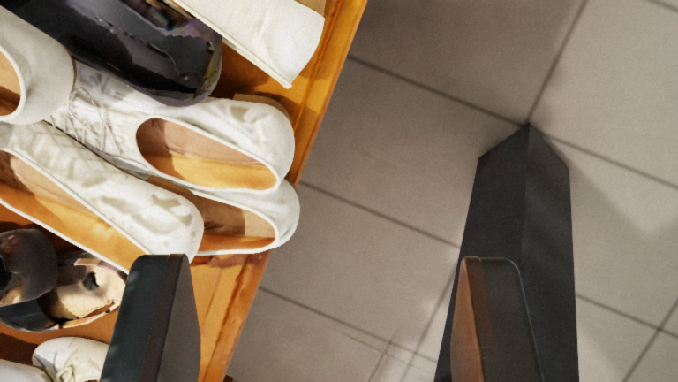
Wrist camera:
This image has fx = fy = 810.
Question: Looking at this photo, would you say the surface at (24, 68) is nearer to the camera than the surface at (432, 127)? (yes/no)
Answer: yes

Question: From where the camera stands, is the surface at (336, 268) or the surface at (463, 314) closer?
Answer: the surface at (463, 314)

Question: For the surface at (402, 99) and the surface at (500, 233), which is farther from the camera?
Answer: the surface at (402, 99)

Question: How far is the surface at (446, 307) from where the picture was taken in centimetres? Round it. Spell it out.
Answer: one hundred fifty-nine centimetres

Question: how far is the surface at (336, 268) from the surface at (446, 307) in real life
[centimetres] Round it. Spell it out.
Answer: twenty-three centimetres

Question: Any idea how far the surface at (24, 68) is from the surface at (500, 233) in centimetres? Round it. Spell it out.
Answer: seventy-two centimetres

